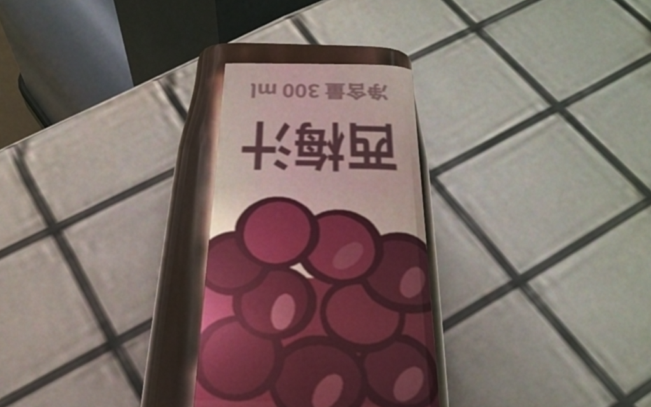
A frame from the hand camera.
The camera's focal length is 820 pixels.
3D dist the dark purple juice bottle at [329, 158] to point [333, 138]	0.5 cm.
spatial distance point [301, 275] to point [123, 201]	8.9 cm.
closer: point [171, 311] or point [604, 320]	Point [171, 311].
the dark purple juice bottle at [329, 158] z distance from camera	16.1 cm.
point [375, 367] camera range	13.7 cm.
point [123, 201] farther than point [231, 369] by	8.2 cm.
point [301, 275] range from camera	14.6 cm.
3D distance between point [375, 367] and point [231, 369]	2.4 cm.
